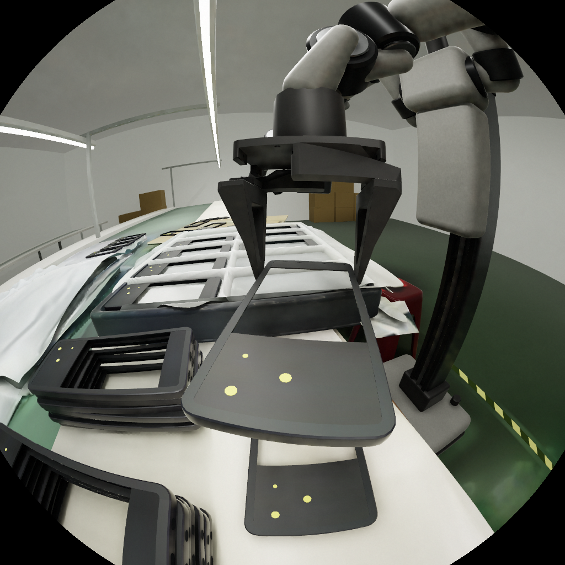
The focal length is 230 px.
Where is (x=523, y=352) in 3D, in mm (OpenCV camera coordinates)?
(1716, 500, 885)

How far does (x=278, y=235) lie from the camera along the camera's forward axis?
0.582 m

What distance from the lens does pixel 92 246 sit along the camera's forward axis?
90.0cm

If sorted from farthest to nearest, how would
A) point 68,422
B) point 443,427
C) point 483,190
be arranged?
point 443,427 → point 483,190 → point 68,422

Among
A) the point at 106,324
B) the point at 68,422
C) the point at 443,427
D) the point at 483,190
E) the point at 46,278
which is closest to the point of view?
the point at 68,422

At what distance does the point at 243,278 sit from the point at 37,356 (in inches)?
13.78

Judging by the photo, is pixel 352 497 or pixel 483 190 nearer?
pixel 352 497

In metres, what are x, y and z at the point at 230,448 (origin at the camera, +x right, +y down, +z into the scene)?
(-0.037, 0.117, 0.127)

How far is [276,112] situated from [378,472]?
0.260 metres

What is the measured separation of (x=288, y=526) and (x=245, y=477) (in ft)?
0.148

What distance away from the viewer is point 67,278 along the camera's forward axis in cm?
33.9

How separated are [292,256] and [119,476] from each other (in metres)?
0.390

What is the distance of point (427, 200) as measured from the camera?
411mm

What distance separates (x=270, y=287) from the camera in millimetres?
292

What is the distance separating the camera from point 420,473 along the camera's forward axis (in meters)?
0.092

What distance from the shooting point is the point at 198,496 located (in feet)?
0.292

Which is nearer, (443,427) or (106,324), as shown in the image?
(106,324)

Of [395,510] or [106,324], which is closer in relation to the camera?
[395,510]

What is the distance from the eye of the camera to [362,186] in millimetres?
154

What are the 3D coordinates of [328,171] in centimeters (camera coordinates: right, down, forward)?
(2.8, -6.7, 12.4)

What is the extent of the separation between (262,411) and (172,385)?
0.088m

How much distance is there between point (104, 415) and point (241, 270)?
257 mm

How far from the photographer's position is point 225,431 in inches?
2.45
